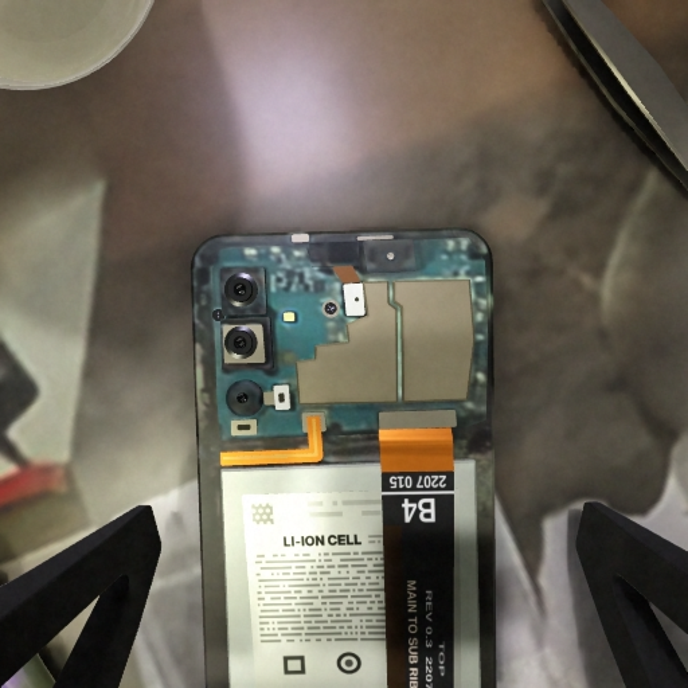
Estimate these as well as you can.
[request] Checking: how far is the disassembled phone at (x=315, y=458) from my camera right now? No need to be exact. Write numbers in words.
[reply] Eleven centimetres.
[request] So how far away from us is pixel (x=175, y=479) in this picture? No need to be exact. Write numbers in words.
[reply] Twelve centimetres.
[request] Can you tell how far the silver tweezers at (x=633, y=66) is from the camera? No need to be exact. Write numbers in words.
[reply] Ten centimetres.
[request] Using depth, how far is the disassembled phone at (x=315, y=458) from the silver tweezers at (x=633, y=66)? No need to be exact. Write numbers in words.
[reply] Twelve centimetres.
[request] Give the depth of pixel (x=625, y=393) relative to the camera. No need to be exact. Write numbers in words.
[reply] Eleven centimetres.
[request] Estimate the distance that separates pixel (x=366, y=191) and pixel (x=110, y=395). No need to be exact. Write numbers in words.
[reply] Eight centimetres.
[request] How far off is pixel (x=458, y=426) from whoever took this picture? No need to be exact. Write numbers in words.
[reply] Eleven centimetres.
